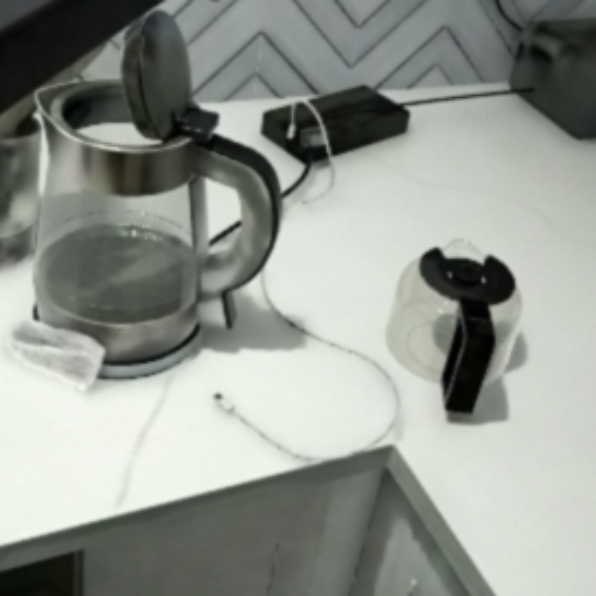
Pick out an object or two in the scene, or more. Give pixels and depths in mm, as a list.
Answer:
- coffee jar (476,305): 838 mm
- glass pitcher (150,233): 768 mm
- black socket block (347,125): 1210 mm

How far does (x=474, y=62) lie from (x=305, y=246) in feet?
1.839

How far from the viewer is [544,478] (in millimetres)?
824

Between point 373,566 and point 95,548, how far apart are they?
1.023 ft

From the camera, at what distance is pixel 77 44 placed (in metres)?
0.285

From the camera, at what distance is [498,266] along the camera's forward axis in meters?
0.900

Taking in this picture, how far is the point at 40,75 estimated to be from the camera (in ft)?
0.884

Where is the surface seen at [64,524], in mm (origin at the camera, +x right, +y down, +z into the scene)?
(-175, 170, 722)

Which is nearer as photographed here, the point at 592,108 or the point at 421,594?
the point at 421,594

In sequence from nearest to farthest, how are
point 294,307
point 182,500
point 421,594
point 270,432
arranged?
point 182,500 → point 270,432 → point 421,594 → point 294,307

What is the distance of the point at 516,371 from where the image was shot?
0.930m

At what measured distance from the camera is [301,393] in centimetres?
86.5

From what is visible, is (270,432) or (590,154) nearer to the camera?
(270,432)

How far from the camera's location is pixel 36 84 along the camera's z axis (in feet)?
0.882

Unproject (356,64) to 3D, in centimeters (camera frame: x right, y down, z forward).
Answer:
(8.5, -34.1, 134.3)

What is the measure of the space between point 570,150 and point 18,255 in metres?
0.794

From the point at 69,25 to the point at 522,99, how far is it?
1.260 meters

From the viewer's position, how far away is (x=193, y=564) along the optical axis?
84.2 cm
